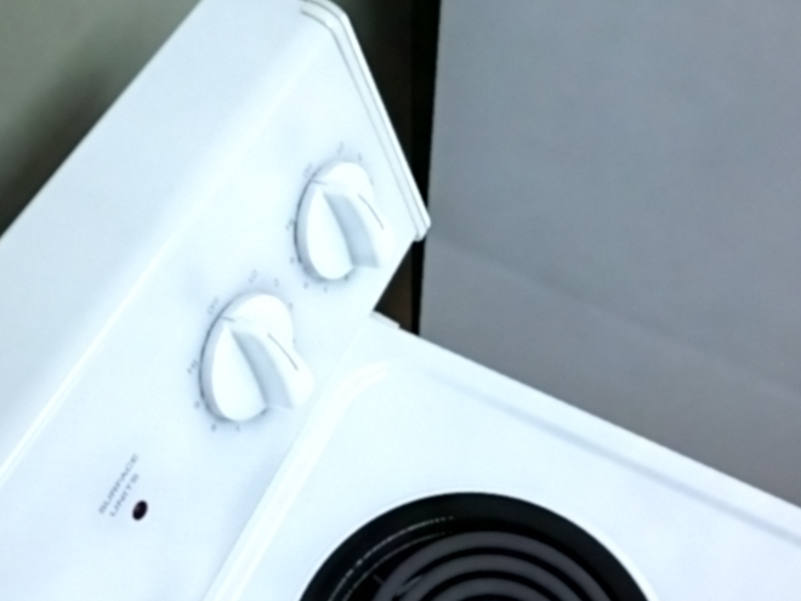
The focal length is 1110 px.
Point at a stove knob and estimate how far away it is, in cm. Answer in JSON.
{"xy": [253, 368], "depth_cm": 42.1}
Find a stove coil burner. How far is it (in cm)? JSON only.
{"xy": [580, 576], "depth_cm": 55.9}
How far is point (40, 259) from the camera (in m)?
0.38
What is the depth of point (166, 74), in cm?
43.3
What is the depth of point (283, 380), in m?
0.42
